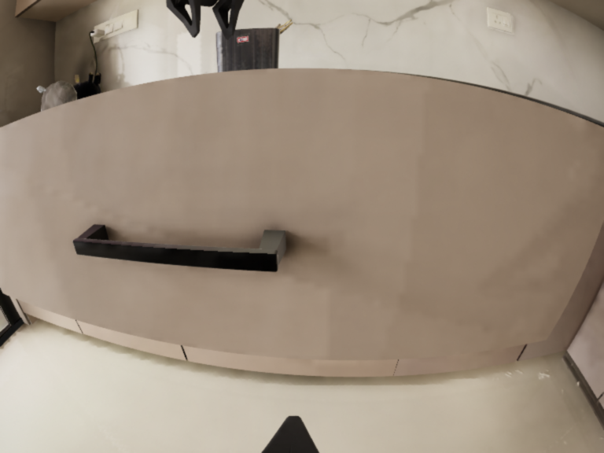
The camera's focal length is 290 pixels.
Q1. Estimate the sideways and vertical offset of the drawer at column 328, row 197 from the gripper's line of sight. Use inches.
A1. 0.6 inches to the right, then 3.4 inches up

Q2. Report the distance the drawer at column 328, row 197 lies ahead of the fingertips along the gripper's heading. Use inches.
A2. around 2.4 inches

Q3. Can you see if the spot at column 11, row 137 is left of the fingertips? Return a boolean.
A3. true

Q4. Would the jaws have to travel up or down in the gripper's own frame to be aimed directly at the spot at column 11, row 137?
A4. up

